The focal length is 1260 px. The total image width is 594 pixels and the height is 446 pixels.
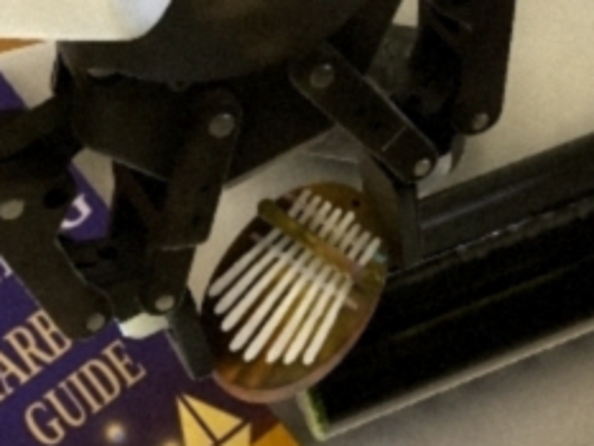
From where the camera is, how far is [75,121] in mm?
274

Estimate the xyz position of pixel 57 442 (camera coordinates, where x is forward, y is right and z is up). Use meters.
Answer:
(0.444, -0.085, -0.078)

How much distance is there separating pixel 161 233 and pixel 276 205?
6.4 cm

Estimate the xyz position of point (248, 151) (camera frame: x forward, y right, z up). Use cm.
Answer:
(30.0, -1.1, 1.7)

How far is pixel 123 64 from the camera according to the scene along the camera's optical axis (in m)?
0.250

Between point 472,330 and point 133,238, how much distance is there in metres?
0.134

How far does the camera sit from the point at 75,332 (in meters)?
0.307

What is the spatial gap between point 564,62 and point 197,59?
11.78 inches

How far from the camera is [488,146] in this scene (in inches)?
19.80

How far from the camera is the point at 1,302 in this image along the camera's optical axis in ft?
1.512

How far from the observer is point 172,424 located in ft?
1.463

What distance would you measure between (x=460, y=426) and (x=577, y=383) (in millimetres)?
48

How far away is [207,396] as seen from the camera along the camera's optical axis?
449mm

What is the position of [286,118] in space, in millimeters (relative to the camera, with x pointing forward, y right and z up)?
(299, -2, 25)

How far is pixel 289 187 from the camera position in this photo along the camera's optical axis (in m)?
0.499

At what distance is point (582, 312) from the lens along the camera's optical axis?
420mm

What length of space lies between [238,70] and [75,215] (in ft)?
0.775

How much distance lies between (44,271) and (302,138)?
0.069m
